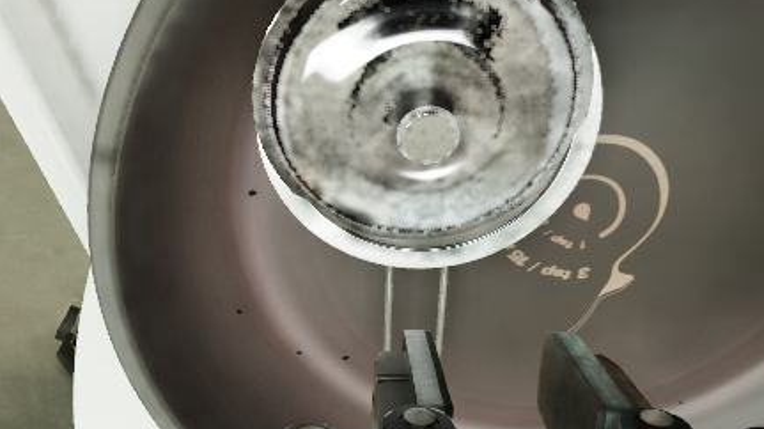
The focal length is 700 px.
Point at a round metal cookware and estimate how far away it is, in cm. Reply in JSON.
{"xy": [468, 128], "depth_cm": 19.8}
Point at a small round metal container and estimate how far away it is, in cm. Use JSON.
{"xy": [463, 245], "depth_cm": 23.1}
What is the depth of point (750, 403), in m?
0.300
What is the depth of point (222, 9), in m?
0.194
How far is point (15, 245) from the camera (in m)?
1.131
